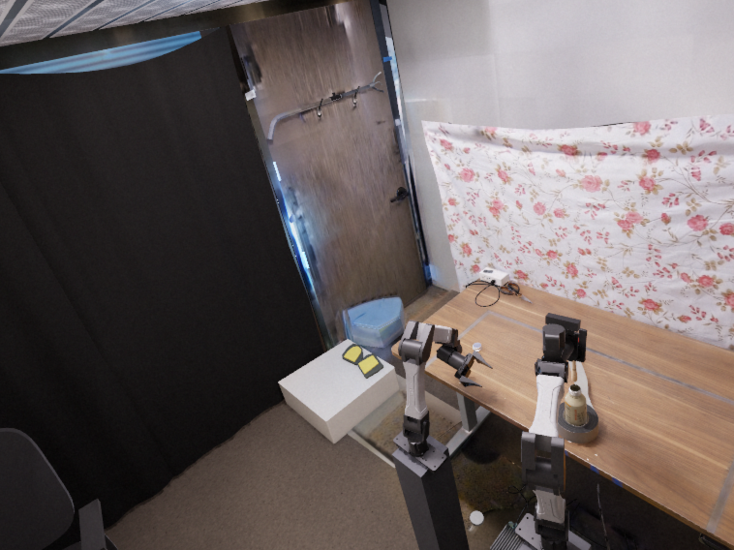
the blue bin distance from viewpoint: 3.05 metres
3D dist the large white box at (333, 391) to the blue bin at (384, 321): 0.54 metres
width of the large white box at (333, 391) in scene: 0.60 metres
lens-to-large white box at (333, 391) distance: 2.89 metres
